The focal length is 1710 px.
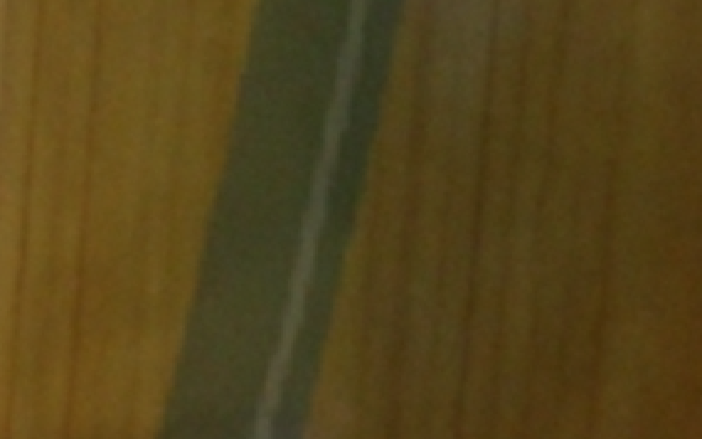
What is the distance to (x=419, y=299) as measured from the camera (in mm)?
83

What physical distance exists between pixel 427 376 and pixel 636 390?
0.01 m

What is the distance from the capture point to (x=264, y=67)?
0.09 metres

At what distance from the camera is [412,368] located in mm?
83

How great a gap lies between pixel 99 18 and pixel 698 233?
0.105ft

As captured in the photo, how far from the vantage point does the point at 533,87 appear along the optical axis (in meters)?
0.08

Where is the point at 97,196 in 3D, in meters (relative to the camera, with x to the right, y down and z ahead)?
(-0.013, -0.001, 0.088)

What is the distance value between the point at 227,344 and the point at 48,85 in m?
0.02

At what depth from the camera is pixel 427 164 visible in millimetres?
83

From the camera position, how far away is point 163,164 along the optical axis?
3.43 inches

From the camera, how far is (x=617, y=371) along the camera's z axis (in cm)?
8.2

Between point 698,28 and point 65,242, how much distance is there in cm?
3.4

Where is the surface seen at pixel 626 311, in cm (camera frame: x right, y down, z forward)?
(1.3, 0.4, 8.2)

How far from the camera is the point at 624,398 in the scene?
8.2 cm

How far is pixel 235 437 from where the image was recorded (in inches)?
3.38

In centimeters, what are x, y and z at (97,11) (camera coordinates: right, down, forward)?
(-1.3, -1.1, 8.8)
